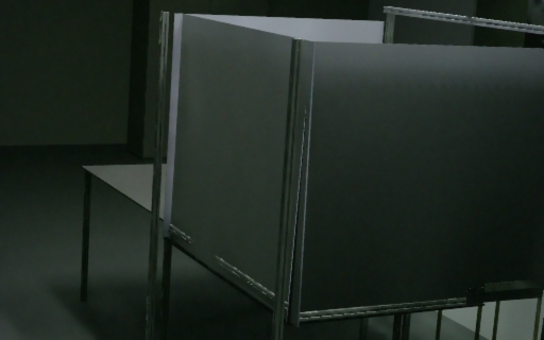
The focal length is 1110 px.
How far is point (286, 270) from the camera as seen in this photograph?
3.871 metres

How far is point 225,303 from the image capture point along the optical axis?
638.7cm

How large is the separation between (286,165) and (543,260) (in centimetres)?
126.1

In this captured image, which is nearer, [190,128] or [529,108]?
[529,108]

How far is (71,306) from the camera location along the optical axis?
20.165 feet

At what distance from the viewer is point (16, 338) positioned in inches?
220.42

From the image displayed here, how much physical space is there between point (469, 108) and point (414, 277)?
0.658 m

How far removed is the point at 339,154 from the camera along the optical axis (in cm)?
388.3

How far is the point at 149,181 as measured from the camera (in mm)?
5835

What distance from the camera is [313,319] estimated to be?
3.992 meters

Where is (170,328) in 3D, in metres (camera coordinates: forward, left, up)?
(5.895, 0.537, -0.841)

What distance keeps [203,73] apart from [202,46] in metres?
0.115

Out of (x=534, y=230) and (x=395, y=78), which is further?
(x=534, y=230)

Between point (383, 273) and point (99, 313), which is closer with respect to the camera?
point (383, 273)

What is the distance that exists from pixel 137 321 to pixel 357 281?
2225mm

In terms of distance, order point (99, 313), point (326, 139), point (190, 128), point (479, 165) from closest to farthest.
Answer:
point (326, 139), point (479, 165), point (190, 128), point (99, 313)

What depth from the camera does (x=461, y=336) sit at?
6.096 meters

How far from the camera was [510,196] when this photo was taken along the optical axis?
167.85 inches

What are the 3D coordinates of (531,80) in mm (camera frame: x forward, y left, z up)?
(4166, -972, 336)

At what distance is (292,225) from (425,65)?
73.8 centimetres

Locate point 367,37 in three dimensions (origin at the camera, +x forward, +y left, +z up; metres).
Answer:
(5.286, -0.452, 0.628)

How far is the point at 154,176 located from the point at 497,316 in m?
2.126

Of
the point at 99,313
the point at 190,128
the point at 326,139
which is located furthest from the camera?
the point at 99,313
